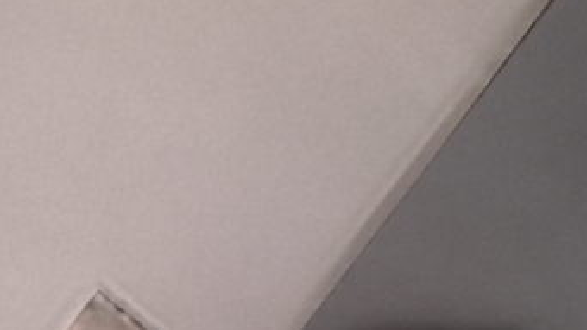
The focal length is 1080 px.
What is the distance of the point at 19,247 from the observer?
0.642 feet

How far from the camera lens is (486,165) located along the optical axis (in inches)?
7.69

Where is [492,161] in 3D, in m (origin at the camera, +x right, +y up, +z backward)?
(0.036, 0.001, -0.195)

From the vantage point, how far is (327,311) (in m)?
0.192

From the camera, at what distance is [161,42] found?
0.200 m

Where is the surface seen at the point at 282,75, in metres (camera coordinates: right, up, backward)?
(-0.002, 0.016, -0.200)

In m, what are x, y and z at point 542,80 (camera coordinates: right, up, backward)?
(0.045, 0.015, -0.197)

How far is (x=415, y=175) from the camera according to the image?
0.650 ft

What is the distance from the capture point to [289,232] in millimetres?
197

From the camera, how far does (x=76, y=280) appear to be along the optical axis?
0.641 feet

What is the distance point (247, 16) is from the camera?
0.201 metres

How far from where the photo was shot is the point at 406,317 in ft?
0.631
